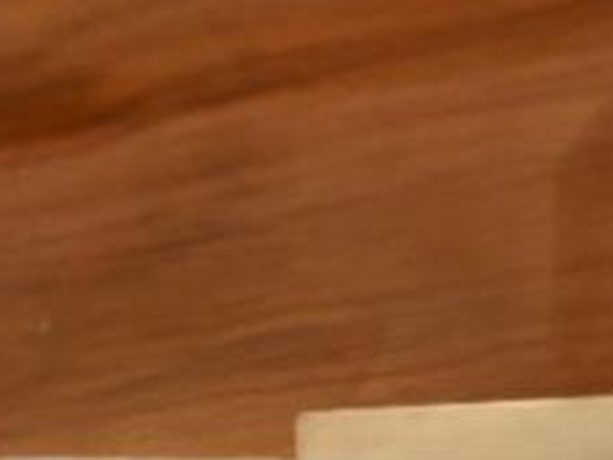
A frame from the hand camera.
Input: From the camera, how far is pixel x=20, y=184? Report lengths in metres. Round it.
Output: About 0.25 m
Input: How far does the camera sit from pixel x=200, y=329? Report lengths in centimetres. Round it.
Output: About 24 cm
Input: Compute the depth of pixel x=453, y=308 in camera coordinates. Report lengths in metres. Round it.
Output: About 0.24 m
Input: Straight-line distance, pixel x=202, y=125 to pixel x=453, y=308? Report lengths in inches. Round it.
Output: About 2 in
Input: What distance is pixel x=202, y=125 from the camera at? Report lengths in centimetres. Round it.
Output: About 25 cm
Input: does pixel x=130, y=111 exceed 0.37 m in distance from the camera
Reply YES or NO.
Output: NO
